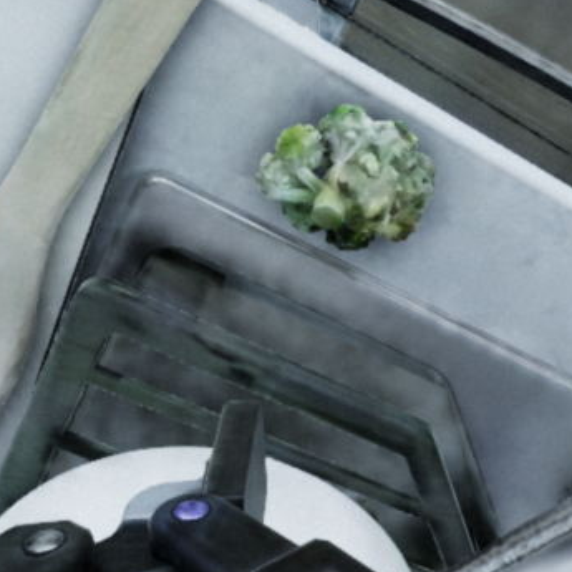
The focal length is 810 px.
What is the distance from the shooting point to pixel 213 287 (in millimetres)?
343

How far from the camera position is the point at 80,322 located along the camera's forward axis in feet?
1.03

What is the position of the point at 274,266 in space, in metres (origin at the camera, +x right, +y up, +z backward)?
(-0.004, 0.007, -0.343)

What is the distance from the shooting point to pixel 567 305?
35.5 centimetres

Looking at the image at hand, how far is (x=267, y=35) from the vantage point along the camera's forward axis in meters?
0.31

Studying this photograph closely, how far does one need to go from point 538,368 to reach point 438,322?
5.4 cm

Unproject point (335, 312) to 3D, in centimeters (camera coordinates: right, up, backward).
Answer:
(2.2, -1.2, -35.1)

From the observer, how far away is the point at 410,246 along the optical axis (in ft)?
1.13

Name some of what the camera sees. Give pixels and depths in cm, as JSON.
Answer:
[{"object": "green vegetable", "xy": [363, 208], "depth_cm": 30.4}, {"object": "hob grate", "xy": [153, 304], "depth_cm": 31.6}]

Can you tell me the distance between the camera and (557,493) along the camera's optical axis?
1.263 ft

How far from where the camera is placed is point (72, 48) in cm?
30.9

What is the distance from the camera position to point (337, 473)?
33.8cm

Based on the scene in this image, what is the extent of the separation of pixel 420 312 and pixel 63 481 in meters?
0.16
